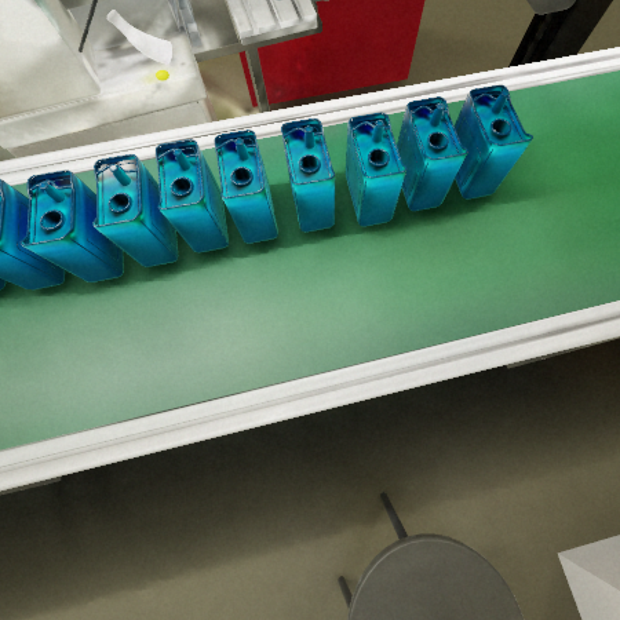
> what is distance between pixel column 161, row 112 and pixel column 441, row 558
Report lengths in centimeters.
Approximately 94.5 centimetres.
> what is distance between pixel column 380, row 192 and pixel column 376, row 14
Report lengths in centimeters.
Approximately 119.5 centimetres.
> what is distance between pixel column 18, row 270 and pixel column 558, row 33
Report lengths in centimeters.
Approximately 117.5 centimetres.
> Tell me how far into the scene pixel column 380, row 192 sits, measured from the camera. Report lengths in centimeters.
Approximately 43.8 centimetres.
> Would you say pixel column 18, row 270 lies more than 60 centimetres from where the camera is? (yes/no)
No.
